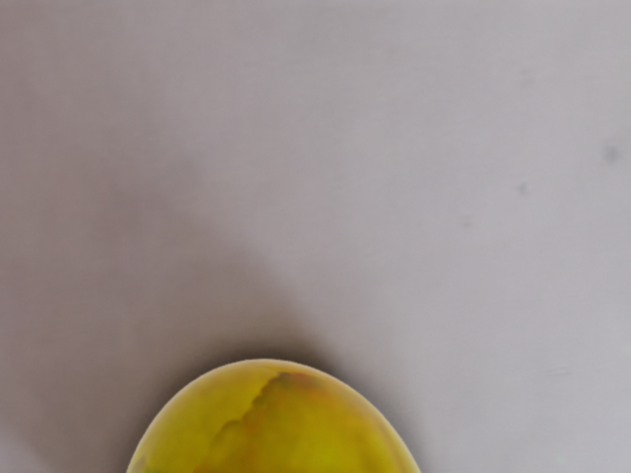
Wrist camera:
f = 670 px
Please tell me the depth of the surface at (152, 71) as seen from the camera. 2.9 inches or so.
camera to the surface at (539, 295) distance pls 3.5 inches.
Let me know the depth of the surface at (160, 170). Maybe 3.1 inches.
